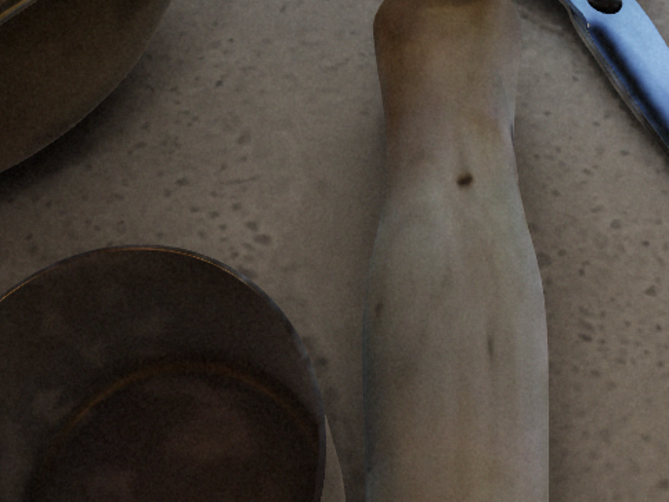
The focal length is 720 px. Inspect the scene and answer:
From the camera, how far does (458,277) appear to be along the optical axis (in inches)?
5.23

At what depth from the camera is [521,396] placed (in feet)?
0.405

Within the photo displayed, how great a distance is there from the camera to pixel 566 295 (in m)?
0.171

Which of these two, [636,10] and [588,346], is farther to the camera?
[636,10]

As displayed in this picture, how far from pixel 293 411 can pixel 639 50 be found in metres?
0.154

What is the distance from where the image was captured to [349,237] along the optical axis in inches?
7.47

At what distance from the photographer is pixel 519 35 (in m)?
0.189

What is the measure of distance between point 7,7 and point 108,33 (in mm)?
41

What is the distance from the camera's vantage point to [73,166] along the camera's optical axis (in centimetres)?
22.3

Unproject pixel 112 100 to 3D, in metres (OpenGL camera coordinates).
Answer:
(-0.077, 0.053, -0.239)

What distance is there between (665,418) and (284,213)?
11.3 cm

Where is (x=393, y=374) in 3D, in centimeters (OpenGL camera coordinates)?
(1.1, -2.2, -12.9)

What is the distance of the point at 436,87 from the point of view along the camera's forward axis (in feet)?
0.543

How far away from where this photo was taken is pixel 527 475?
0.383ft

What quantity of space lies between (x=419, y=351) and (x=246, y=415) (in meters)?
0.054
